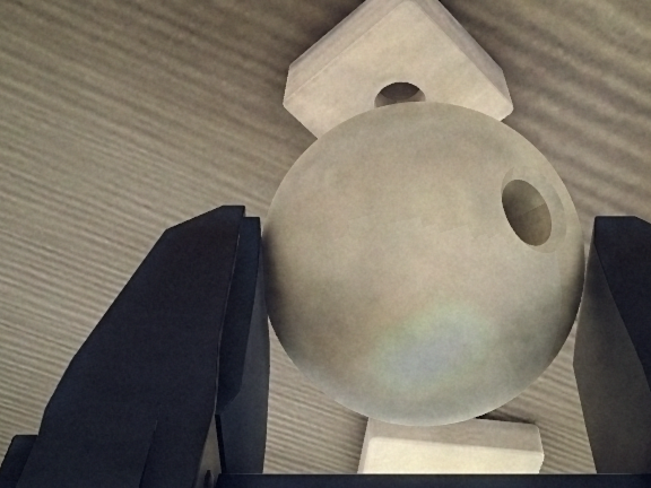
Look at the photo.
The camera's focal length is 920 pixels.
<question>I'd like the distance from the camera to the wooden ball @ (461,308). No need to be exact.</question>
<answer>Estimated at 10 cm.</answer>
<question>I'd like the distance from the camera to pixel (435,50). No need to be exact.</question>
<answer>Estimated at 16 cm.</answer>
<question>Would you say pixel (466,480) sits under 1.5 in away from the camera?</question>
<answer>no</answer>
